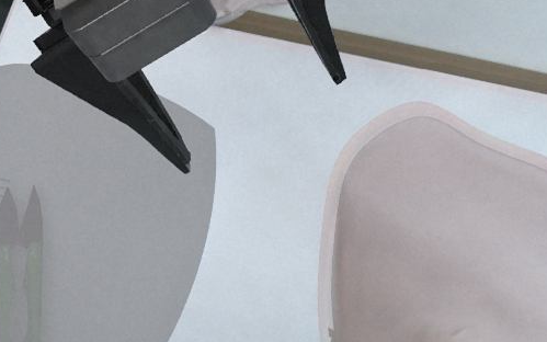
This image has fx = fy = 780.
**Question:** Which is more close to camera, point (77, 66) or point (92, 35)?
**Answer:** Point (92, 35)

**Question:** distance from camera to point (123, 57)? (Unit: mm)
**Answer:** 238 millimeters

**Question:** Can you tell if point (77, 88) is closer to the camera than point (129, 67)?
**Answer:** No

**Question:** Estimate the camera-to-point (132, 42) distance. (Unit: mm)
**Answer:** 236 millimeters

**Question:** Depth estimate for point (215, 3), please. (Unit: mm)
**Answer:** 511 millimeters

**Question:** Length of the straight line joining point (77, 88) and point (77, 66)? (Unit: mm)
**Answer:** 9 millimeters

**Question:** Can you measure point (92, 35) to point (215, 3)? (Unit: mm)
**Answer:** 290 millimeters

